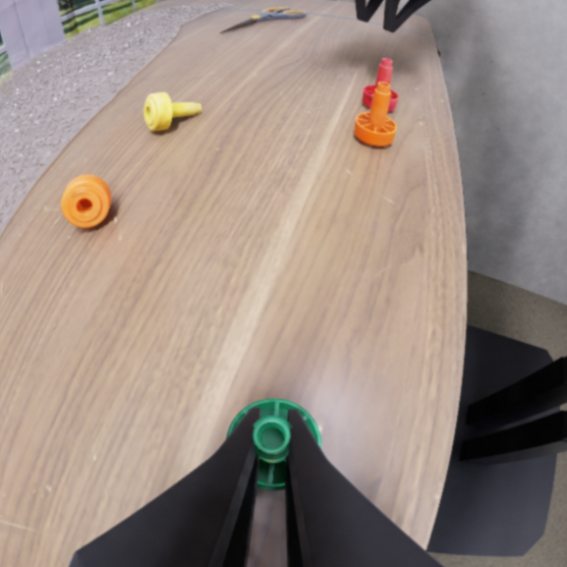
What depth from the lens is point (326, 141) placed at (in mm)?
245

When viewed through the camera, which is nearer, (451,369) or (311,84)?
(451,369)

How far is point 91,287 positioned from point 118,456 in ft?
0.320

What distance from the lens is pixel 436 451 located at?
12.9 centimetres

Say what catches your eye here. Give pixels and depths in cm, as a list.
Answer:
- orange toy (83,203): 18.7 cm
- scissors (286,15): 46.0 cm
- yellow toy (164,112): 23.3 cm

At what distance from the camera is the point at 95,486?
116 mm

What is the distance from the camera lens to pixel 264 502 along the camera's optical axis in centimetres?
11.8

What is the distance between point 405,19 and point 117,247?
12.62 inches

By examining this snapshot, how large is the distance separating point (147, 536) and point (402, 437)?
0.412 ft

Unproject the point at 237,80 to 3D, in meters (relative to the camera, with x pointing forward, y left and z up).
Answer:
(0.310, 0.048, 0.218)

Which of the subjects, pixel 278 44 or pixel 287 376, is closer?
pixel 287 376

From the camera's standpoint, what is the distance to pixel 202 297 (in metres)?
0.170

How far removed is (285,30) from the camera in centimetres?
42.2

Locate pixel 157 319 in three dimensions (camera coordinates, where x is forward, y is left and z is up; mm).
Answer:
(163, 65, -19)

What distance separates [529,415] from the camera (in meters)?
0.531

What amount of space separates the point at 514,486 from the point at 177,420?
90.0cm

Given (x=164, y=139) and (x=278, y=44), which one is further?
(x=278, y=44)

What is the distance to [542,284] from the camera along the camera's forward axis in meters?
1.130
